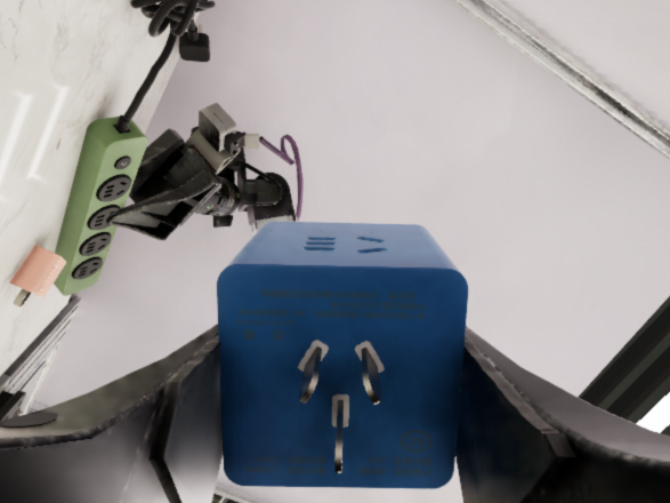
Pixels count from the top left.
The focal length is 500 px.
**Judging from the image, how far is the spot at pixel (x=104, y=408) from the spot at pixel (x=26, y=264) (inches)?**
Roughly 19 in

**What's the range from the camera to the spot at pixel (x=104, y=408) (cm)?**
Roughly 8 cm

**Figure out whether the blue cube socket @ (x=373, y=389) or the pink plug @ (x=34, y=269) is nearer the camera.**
The blue cube socket

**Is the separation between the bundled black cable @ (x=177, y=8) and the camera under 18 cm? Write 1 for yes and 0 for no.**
0

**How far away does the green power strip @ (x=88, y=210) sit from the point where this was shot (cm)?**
Roughly 51 cm

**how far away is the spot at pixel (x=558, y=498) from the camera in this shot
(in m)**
Roughly 0.08 m

